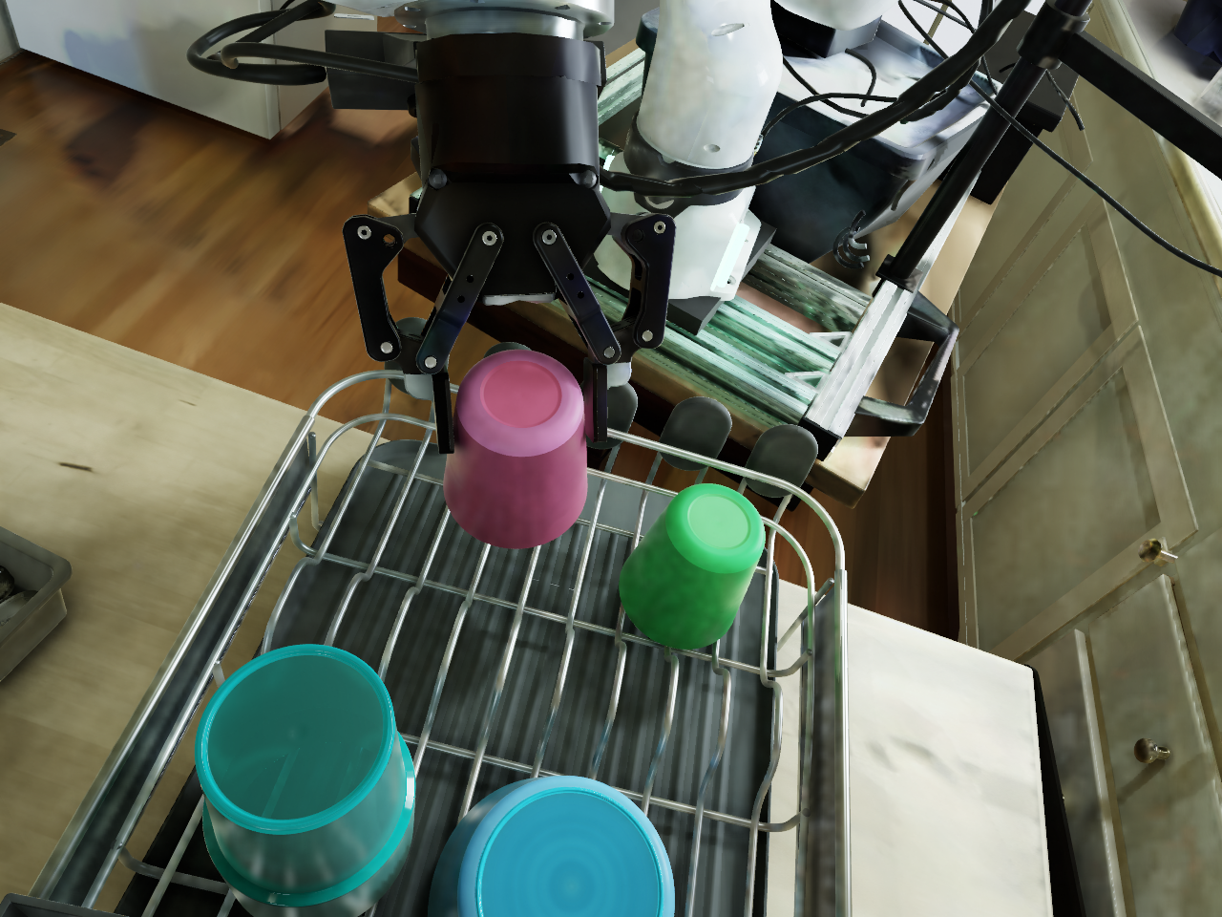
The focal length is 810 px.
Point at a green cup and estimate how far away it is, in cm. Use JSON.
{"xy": [664, 571], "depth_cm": 45.2}
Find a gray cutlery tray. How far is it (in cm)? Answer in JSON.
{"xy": [42, 576], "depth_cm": 45.6}
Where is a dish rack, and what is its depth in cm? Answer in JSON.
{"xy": [824, 843], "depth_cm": 39.9}
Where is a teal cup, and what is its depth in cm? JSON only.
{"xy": [284, 730], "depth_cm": 28.3}
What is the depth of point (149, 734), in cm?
36.0
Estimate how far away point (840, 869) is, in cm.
36.4
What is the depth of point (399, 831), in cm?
34.0
